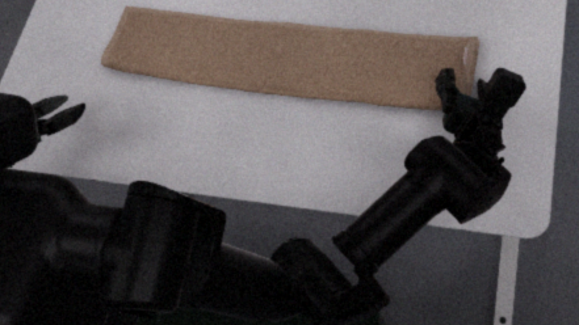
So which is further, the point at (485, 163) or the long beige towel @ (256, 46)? the long beige towel @ (256, 46)
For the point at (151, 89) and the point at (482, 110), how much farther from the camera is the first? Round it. 0.4 m
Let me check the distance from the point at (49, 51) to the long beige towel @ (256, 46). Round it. 0.5 m
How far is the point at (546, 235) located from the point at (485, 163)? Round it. 1.0 m
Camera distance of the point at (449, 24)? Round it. 1.5 m
